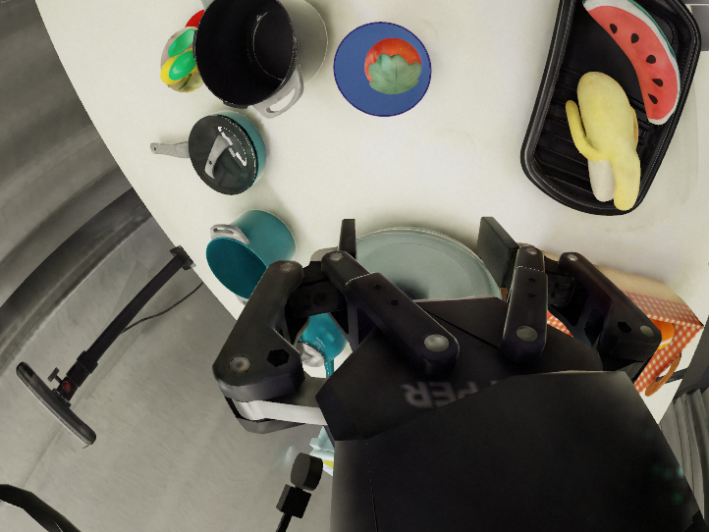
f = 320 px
Query: Where along the depth axis is the black pot seen at (x=247, y=37), counting from the camera in millimeters?
Result: 282
Query: Need the camera-distance difference: the teal pan seen at (x=217, y=155) minus the watermelon toy seen at (x=622, y=27). Answer in millimeters.
Result: 210
Query: Tell me if the surface at (x=364, y=347) is farther away than the red fruit seen at (x=390, y=76). (yes/no)
Result: No
Query: Tell me how far it is between the teal pan seen at (x=217, y=155) and the banana toy seen at (x=603, y=130). Answer in millimeters.
Result: 406
Query: If you stretched a string from the watermelon toy seen at (x=622, y=27) straight to the red fruit seen at (x=390, y=76), how long would it be in millimeters?
Result: 210
Query: Which would the camera see as farther away: the surface at (x=455, y=140) or the surface at (x=100, y=363)?
Result: surface at (x=100, y=363)
